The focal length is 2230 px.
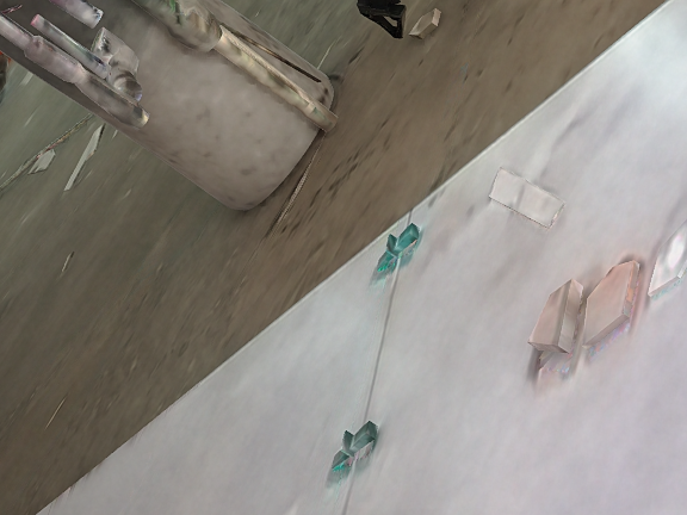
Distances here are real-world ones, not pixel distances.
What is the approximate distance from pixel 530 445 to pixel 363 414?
0.38 m

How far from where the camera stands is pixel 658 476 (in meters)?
1.80

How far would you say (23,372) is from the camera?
3.80 metres

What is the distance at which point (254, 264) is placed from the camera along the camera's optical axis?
310.3 cm

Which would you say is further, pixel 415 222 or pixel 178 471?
pixel 178 471

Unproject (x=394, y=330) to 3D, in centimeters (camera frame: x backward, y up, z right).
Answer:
(-242.2, -8.0, 5.5)

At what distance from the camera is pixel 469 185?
247.6 centimetres

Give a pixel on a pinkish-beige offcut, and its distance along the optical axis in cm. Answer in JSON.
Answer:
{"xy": [618, 292], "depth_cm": 201.7}

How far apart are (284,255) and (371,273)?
46.1cm

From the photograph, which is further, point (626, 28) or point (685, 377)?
point (626, 28)

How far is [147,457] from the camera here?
9.398 feet

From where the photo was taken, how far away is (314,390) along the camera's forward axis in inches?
99.13

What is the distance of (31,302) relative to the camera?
4019 mm

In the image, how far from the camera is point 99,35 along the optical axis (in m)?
2.93

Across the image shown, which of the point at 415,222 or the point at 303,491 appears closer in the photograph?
the point at 303,491

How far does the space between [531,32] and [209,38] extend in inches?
20.37

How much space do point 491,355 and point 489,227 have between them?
22.2 centimetres

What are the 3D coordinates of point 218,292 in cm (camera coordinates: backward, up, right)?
(-316.4, -5.0, -17.7)
